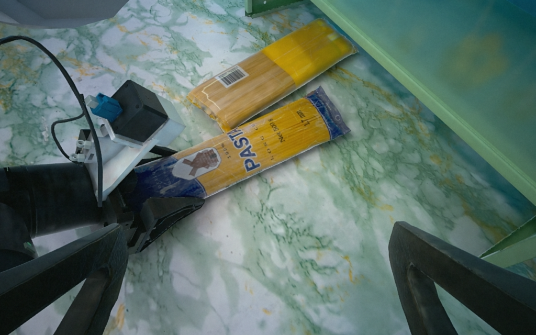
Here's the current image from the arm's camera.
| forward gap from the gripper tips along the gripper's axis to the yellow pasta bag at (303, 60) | 358 mm. |
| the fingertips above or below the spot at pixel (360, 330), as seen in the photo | Above. |
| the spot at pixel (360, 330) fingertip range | 225 mm. |
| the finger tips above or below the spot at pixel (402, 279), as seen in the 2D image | Above. |
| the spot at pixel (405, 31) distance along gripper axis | 253 mm. |
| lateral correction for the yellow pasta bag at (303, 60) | Right. |
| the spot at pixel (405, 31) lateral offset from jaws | Right by 144 mm. |
